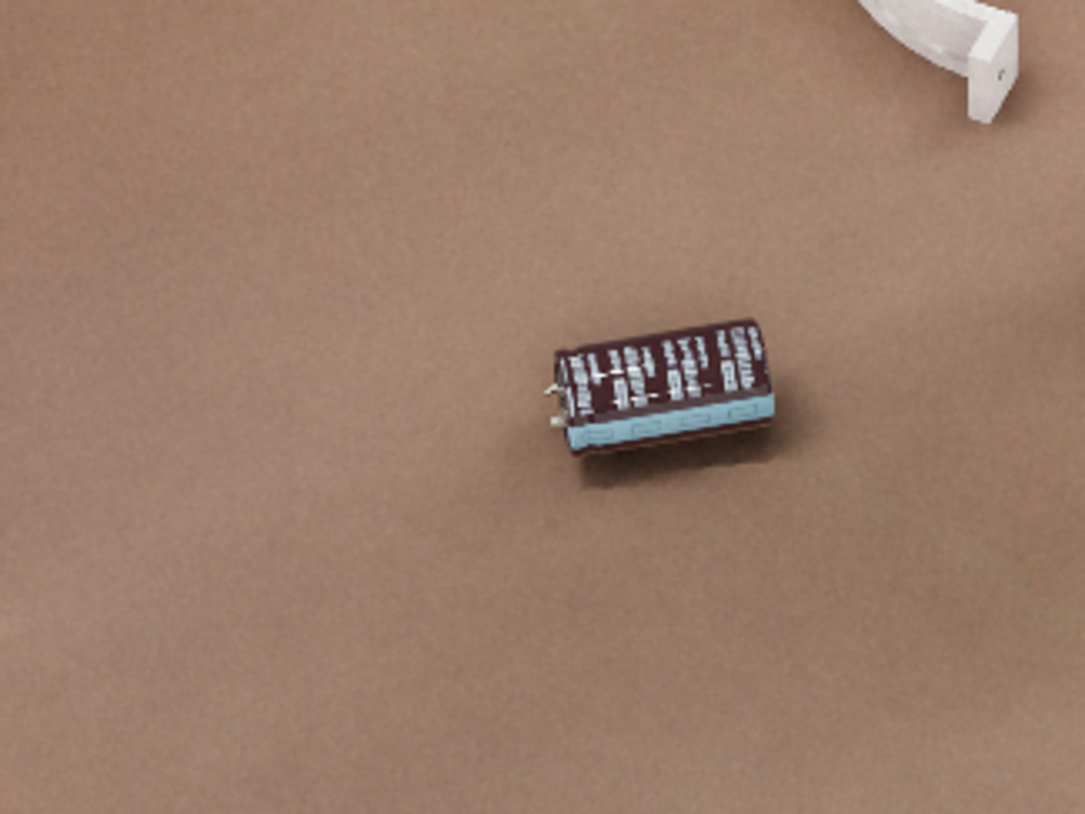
Q1. How broad is the electrolytic capacitor at (656, 398)? A rough figure will do. Don't use digits.
A1. Three centimetres

Q2. Distance of the electrolytic capacitor at (656, 398) from the lens? A rough figure will do. Don't use digits.
A2. One hundred fifty-six centimetres

Q3. Need to know how long the electrolytic capacitor at (656, 398) is before moving on. A rough figure will do. Don't use digits.
A3. Six centimetres

